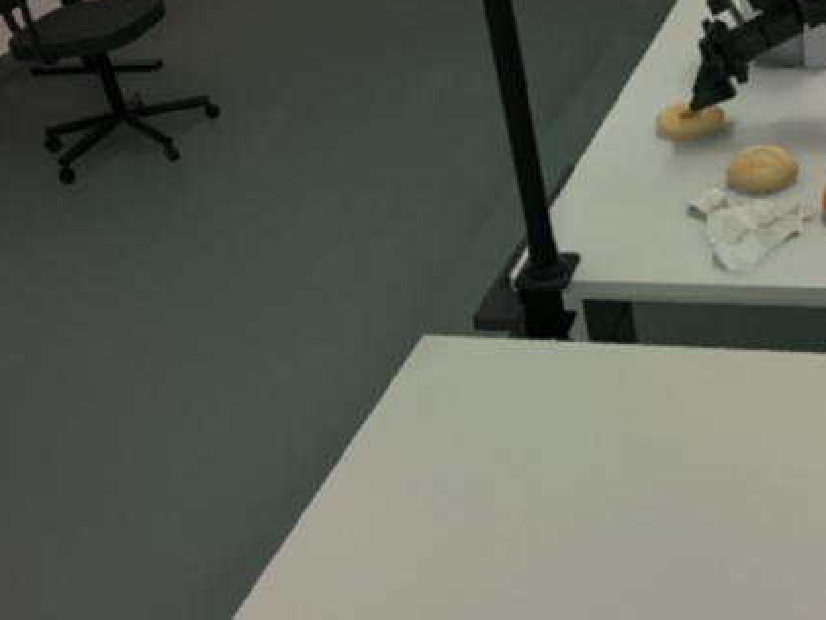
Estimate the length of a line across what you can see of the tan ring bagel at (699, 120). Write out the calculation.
Actual size: about 11.0 cm
Edges: (655, 120), (724, 120)
Size in pixels = 724 - 655 = 69 px
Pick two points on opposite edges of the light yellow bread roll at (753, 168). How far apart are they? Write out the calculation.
Actual size: about 9.9 cm
Edges: (728, 168), (798, 168)
Size in pixels = 798 - 728 = 70 px
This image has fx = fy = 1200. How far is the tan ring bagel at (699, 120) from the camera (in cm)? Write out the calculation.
Depth = focal length * actual size / size in pixels = 1200 * 11.0 / 69 = 191.3 cm
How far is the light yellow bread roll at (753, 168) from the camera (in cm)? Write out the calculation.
Depth = focal length * actual size / size in pixels = 1200 * 9.9 / 70 = 169.7 cm
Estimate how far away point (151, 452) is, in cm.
269.4
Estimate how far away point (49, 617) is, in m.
2.281
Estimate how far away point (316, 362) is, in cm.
291.4
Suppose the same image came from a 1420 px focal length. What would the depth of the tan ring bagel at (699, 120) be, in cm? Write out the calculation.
Depth = focal length * actual size / size in pixels = 1420 * 11.0 / 69 = 226.4 cm
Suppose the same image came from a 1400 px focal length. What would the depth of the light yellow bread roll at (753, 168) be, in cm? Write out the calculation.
Depth = focal length * actual size / size in pixels = 1400 * 9.9 / 70 = 198.0 cm
